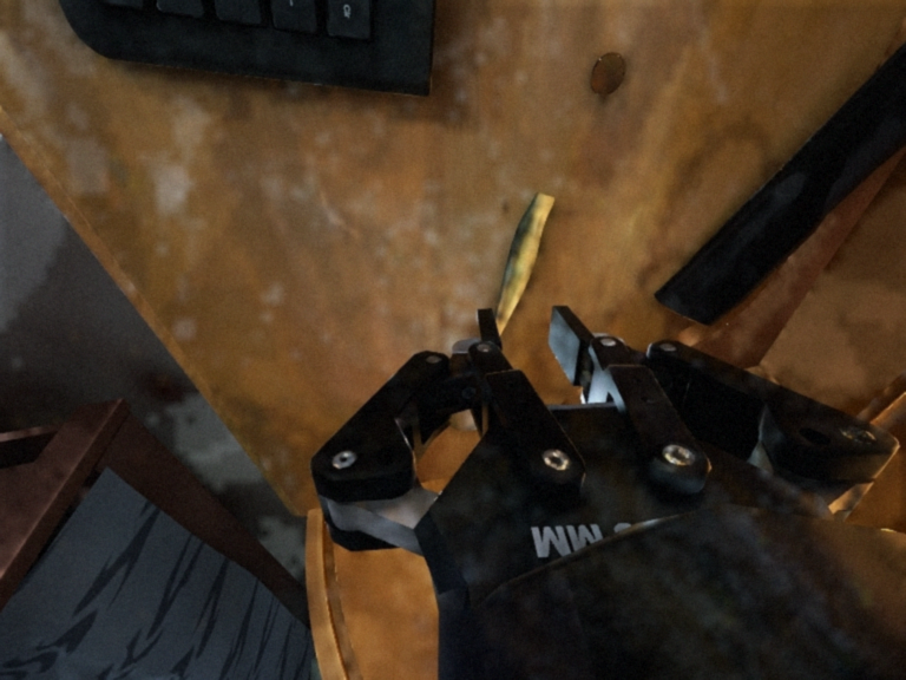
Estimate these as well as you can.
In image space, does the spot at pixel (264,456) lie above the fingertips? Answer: No.
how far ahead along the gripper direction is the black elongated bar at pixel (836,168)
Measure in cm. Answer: Along the gripper's pointing direction, the black elongated bar lies ahead of the fingertips by 8.1 centimeters.
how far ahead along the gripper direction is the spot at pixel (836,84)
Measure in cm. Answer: Along the gripper's pointing direction, the spot at pixel (836,84) lies ahead of the fingertips by 10.2 centimeters.
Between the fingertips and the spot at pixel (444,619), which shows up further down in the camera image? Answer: The spot at pixel (444,619) is further down in the camera image.
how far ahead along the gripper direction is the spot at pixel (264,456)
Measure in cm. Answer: Along the gripper's pointing direction, the spot at pixel (264,456) lies ahead of the fingertips by 7.5 centimeters.
